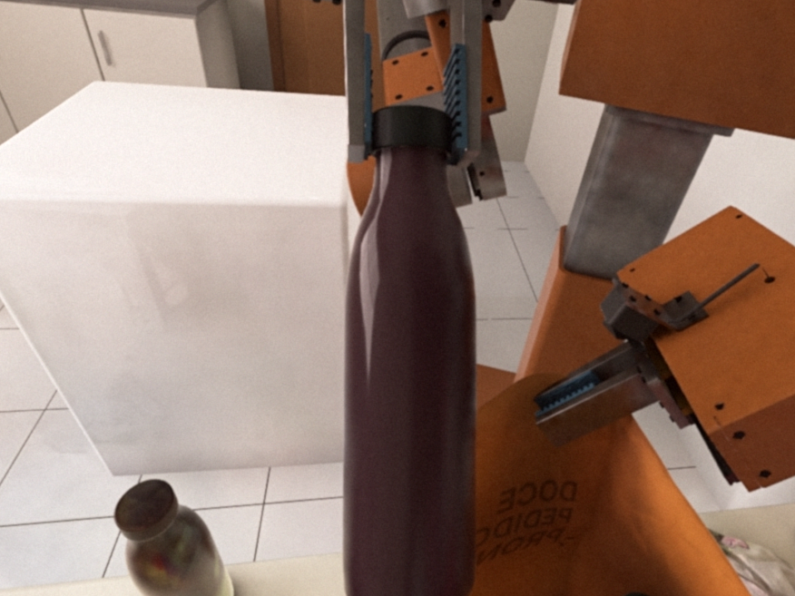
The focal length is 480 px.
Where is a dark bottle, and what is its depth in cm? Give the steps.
Position in the image: (410, 590)
Endpoints: (343, 389), (476, 389)
Span in the image = 476 − 343 = 133 px
Physical span ≈ 4.7 cm
Distance = focal length × physical span / span in the image = 480 × 4.7 / 133 = 17.0 cm
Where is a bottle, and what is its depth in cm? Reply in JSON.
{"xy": [172, 581], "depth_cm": 31.1}
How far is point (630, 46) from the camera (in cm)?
51.2
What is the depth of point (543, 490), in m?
0.343
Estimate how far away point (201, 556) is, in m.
0.325
